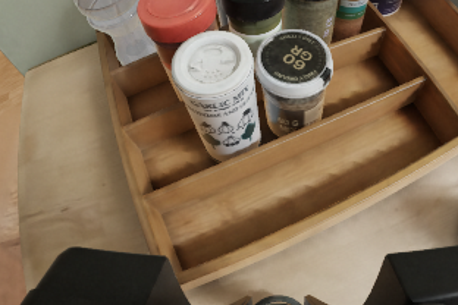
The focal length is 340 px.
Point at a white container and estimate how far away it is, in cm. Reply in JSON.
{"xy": [219, 90], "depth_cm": 18.8}
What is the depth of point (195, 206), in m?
0.270
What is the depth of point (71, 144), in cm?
30.7
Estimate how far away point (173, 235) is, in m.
0.259
